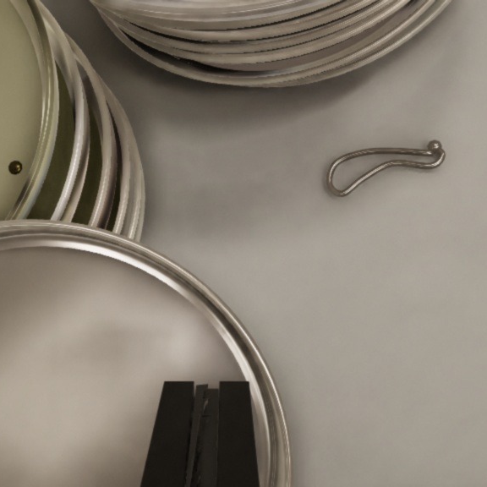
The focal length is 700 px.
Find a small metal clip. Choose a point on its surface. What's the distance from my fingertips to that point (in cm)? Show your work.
Where the fingertips would meet: pixel (207, 439), depth ~ 15.6 cm
Small metal clip: pixel (437, 145), depth ~ 23.9 cm
Forward = object depth - fingertip depth = 23.9 - 15.6 = 8.3 cm
Right of the fingertips ~ 7.5 cm
Down from the fingertips ~ -7.7 cm
Total distance = sqrt(forward**2 + right**2 + down**2) = sqrt(8.3**2 + 7.5**2 + (-7.7)**2) = 13.6 cm
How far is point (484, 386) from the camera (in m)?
0.216
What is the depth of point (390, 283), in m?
0.233
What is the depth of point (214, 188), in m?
0.260
